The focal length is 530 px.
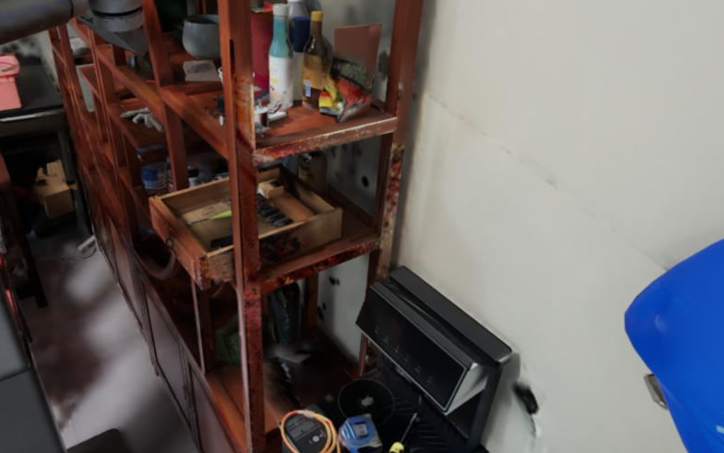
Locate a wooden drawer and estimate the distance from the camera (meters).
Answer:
[194, 258], 0.902 meters

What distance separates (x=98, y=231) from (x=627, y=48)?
8.035 ft

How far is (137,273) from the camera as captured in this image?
182.3 cm

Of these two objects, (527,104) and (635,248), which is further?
(527,104)

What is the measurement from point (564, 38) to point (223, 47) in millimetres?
468

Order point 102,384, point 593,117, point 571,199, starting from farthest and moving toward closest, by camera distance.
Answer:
point 102,384
point 571,199
point 593,117

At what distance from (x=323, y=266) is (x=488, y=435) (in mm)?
484

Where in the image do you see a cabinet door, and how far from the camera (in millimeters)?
(169, 353), 1753 millimeters

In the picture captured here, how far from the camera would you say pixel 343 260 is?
3.520 ft

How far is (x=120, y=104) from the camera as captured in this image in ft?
4.899

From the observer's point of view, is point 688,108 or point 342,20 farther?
point 342,20

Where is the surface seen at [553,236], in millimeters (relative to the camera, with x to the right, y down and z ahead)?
(294, 14, 832)

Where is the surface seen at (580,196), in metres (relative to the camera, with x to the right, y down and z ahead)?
(0.313, -0.044, 0.772)

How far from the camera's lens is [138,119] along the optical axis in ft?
4.571

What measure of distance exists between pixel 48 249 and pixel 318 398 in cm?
206.2

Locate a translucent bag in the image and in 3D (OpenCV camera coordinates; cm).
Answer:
(205, 73), at (-37.8, -36.9, 124.9)

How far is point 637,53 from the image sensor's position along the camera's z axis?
25.61 inches

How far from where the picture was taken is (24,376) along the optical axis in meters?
1.197

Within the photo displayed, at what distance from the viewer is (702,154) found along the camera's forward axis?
627 millimetres

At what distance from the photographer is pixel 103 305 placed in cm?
240.5
